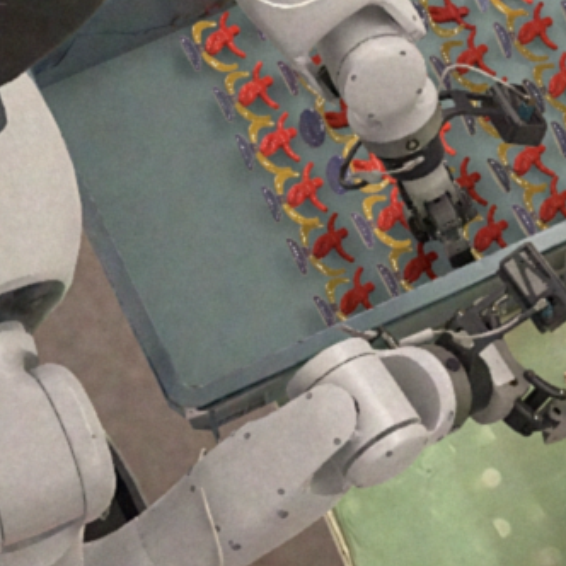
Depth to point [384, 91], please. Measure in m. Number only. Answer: 2.41
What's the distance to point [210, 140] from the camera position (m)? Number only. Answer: 2.71
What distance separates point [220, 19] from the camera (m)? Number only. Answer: 2.74
